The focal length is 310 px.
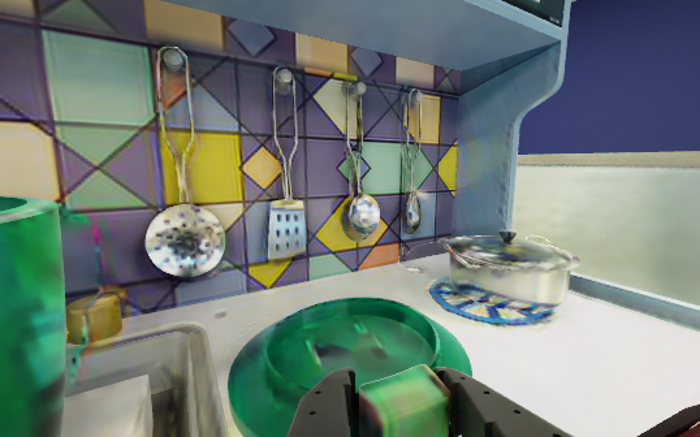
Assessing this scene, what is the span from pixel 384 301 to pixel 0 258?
14.2cm

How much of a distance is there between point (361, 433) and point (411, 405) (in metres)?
0.021

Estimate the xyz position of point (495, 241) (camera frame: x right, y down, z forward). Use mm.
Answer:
(125, 20, 257)

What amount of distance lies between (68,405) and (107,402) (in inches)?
0.66

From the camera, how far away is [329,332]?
160 mm

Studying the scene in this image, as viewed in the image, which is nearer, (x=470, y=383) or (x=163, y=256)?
(x=470, y=383)

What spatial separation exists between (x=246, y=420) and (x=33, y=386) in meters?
0.056

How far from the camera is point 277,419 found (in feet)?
0.336

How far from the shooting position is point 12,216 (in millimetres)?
72

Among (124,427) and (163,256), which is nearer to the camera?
(124,427)

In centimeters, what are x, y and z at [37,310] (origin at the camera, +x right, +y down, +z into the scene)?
(-7.2, 2.1, 7.8)

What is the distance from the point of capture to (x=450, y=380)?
8.9 centimetres

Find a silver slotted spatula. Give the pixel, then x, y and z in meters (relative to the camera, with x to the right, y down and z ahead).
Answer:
(286, 245), at (-0.048, 0.022, 0.251)

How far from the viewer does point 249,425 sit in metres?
0.104

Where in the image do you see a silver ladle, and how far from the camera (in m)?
[363,213], 0.293 m

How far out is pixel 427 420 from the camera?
8.5 centimetres

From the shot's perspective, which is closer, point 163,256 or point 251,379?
point 251,379

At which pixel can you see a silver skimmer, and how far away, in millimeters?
[172,232], 219 millimeters

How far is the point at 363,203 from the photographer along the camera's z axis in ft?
0.948

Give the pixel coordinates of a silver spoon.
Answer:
(415, 217)

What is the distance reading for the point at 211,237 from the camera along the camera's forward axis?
22.9cm

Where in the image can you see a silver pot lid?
(482, 250)
